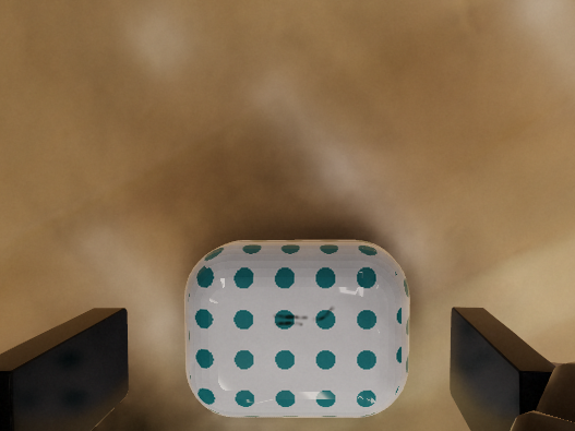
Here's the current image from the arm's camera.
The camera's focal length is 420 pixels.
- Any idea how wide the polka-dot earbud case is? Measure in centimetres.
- 5.7 centimeters
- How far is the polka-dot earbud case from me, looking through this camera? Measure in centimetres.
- 10.4 centimeters
